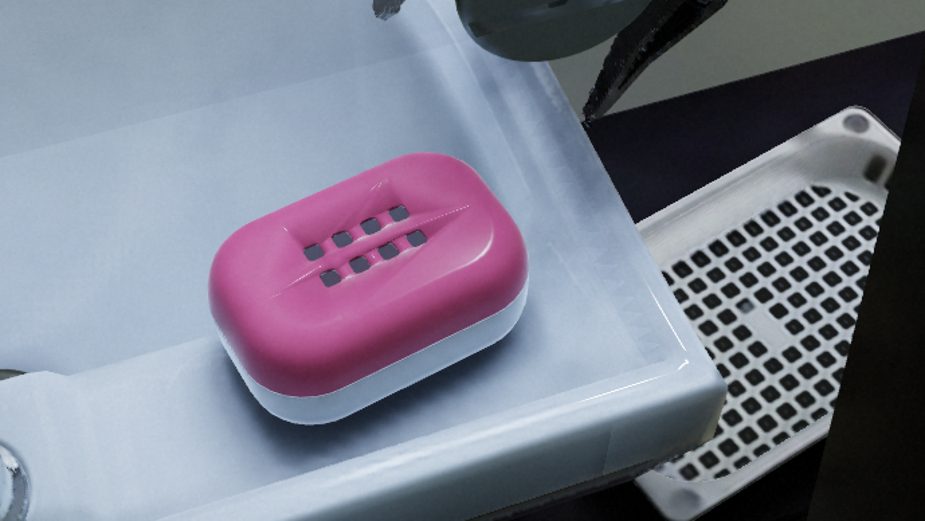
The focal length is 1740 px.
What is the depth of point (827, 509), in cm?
72.4
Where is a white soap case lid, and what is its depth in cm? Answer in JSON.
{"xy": [369, 387], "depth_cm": 63.9}
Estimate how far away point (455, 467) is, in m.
0.628
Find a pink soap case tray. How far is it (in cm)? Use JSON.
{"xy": [478, 275], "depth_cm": 63.9}
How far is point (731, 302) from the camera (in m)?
1.027
